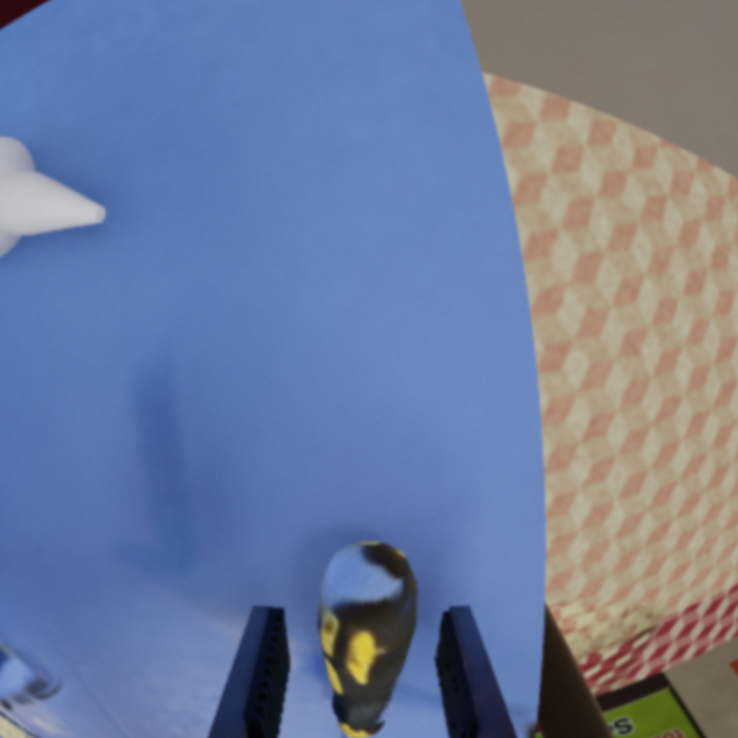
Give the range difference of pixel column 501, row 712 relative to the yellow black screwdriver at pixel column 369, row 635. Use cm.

About -2.4 cm.

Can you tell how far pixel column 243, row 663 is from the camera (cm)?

About 9.2 cm.

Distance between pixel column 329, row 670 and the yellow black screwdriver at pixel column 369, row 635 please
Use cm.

About 2.8 cm.

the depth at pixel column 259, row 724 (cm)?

About 7.6 cm.

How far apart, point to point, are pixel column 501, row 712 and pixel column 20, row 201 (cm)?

About 16.0 cm.

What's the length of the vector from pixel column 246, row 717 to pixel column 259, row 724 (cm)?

About 0.3 cm.

